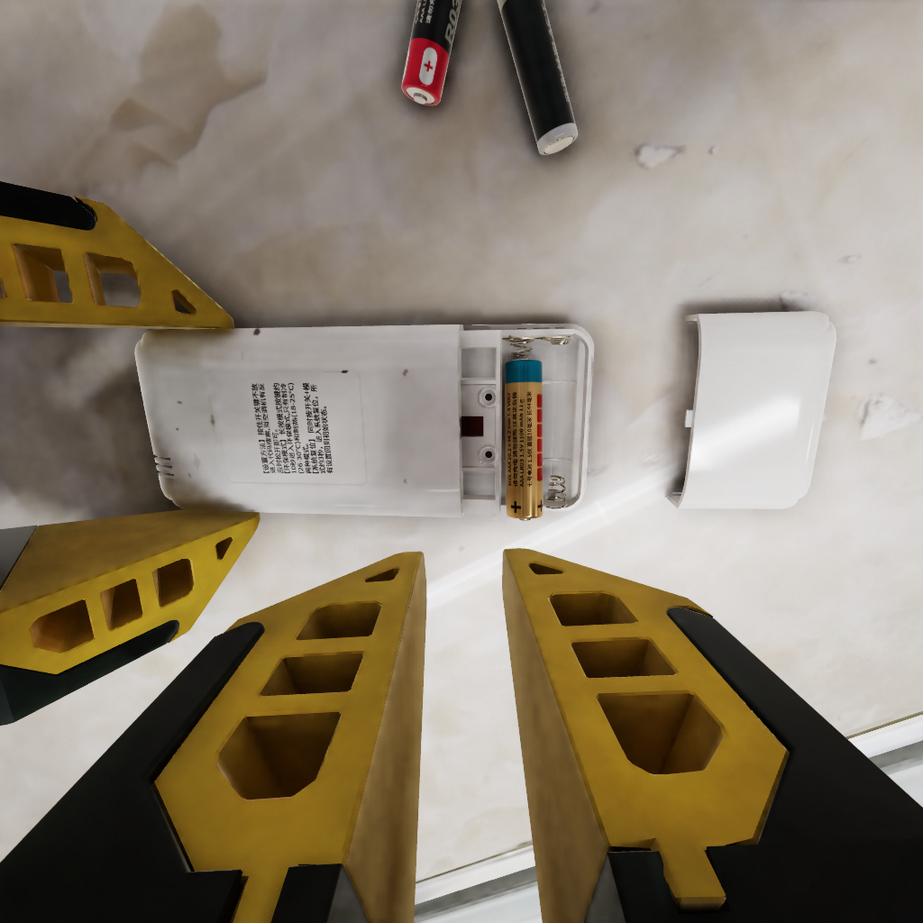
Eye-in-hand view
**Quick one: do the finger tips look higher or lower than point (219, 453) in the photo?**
Lower.

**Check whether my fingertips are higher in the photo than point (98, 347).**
No.

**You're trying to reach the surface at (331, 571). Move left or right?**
left

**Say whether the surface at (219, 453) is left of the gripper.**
Yes.

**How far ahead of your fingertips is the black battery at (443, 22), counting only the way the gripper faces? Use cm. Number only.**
7.8

